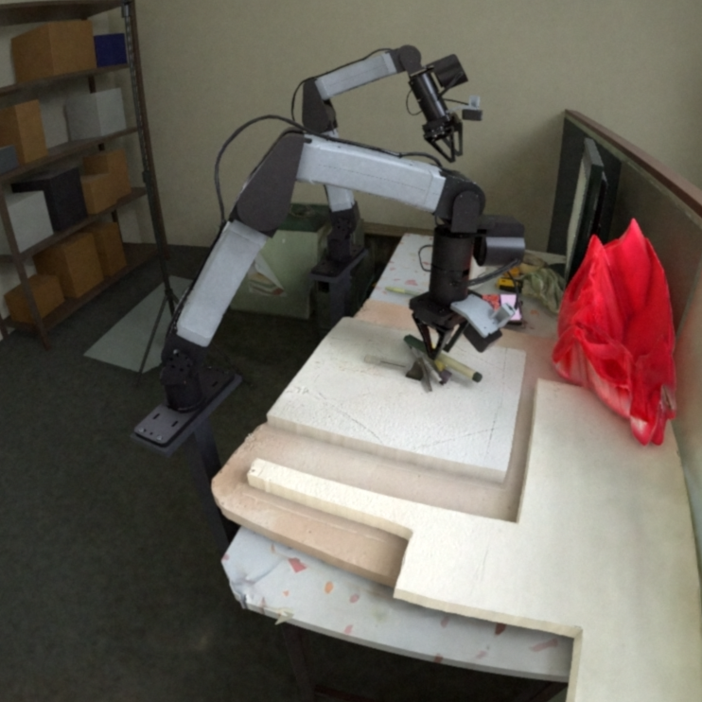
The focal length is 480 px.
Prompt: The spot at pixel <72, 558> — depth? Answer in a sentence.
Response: Judging by eye, the spot at pixel <72, 558> is 45.4 in from the camera.

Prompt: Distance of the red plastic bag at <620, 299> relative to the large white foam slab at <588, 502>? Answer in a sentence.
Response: Between the large white foam slab at <588, 502> and the red plastic bag at <620, 299>, the distance is 16.5 in.

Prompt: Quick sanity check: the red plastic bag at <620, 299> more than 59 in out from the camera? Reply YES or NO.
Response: NO

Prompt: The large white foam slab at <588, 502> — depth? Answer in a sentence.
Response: Relative to the camera, the large white foam slab at <588, 502> sits at a depth of 20.9 in.

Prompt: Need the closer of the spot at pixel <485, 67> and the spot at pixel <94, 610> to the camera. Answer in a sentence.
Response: Looking at the spot at pixel <485, 67> and the spot at pixel <94, 610>, the camera sits closer to the spot at pixel <94, 610>.

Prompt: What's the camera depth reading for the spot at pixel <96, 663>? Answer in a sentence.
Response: The spot at pixel <96, 663> appears at a camera distance of 35.4 in.

